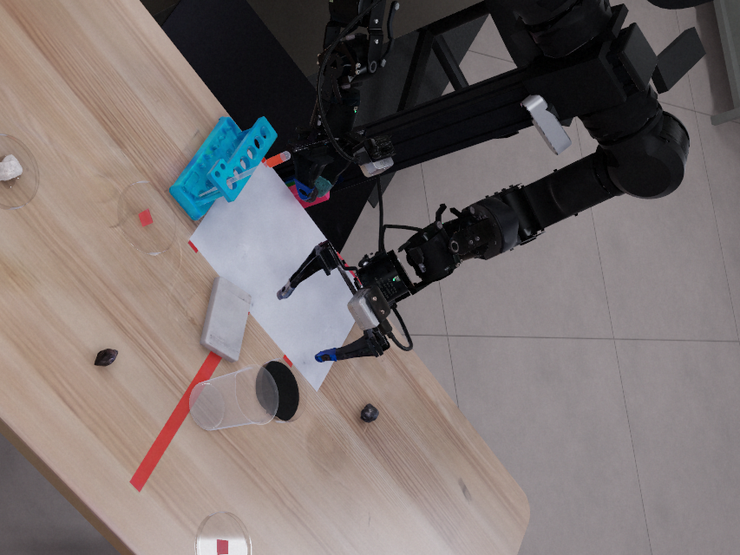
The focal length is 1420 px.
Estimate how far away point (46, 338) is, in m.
1.68
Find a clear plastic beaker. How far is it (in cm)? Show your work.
Position in the image: (210, 398)
Edge pixels: (189, 401), (278, 392)
Span in pixels = √((278 − 189)² + (401 − 392)²) = 89 px
True span ≈ 11.5 cm
Depth = focal length × true span / span in pixels = 1420 × 11.5 / 89 = 183.5 cm
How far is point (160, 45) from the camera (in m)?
1.93
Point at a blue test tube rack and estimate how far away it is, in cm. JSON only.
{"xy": [207, 170], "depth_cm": 191.8}
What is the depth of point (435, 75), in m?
3.73
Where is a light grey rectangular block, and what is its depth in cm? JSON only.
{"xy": [223, 310], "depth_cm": 188.7}
